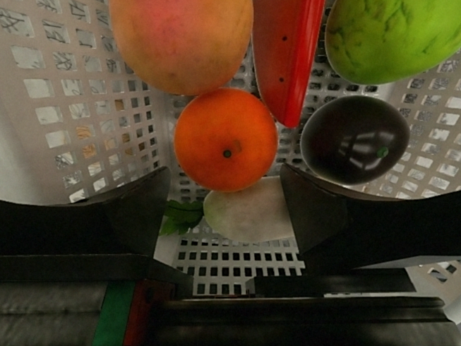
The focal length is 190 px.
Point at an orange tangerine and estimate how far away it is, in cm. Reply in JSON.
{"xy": [220, 142], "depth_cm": 11.3}
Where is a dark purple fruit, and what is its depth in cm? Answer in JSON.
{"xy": [363, 123], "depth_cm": 10.9}
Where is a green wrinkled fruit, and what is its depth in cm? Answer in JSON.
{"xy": [375, 30], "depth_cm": 9.1}
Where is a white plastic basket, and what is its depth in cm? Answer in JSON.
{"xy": [13, 133], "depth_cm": 6.9}
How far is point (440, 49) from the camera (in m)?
0.088
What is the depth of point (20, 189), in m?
0.075
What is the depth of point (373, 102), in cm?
11.4
